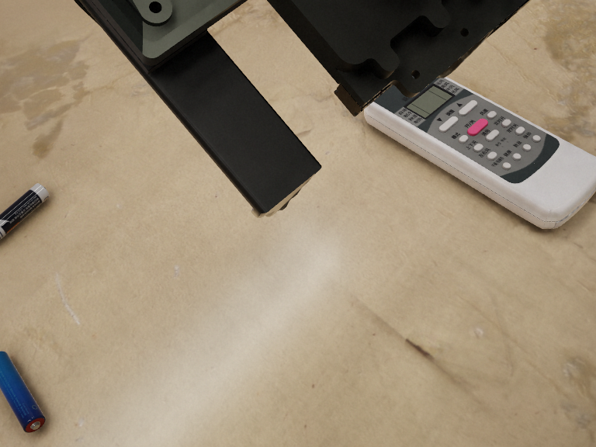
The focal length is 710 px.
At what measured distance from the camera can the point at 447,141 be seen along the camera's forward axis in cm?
40.4

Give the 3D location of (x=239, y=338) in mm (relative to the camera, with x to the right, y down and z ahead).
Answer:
(-29, 56, 345)

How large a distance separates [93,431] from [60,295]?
7.9 centimetres

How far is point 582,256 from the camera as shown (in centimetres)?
37.3

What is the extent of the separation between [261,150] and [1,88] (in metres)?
0.338

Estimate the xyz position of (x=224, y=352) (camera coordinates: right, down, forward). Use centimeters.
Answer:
(-3.5, 6.2, 34.0)

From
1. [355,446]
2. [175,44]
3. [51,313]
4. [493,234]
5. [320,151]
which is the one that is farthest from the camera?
[320,151]

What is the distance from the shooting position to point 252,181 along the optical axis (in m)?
0.194

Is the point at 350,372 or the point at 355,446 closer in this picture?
the point at 355,446

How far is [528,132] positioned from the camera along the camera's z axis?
1.336 ft

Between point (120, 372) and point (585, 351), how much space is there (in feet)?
0.717

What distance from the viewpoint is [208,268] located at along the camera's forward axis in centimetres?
37.2

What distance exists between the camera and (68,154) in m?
0.427

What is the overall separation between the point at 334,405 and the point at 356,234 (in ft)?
0.326

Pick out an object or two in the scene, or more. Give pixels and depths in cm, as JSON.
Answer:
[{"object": "white remote control", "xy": [484, 128], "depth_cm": 41.0}]

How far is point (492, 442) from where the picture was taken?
311mm

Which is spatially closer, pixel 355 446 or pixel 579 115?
pixel 355 446

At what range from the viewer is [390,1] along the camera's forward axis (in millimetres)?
188
